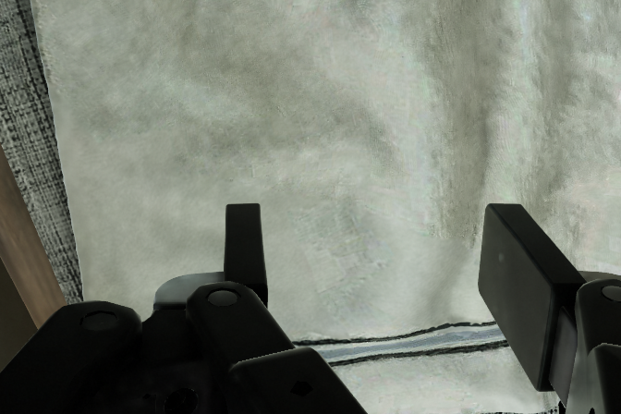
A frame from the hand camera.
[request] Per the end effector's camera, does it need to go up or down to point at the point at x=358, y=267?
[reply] down
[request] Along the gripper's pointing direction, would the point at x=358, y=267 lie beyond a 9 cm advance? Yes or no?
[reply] yes
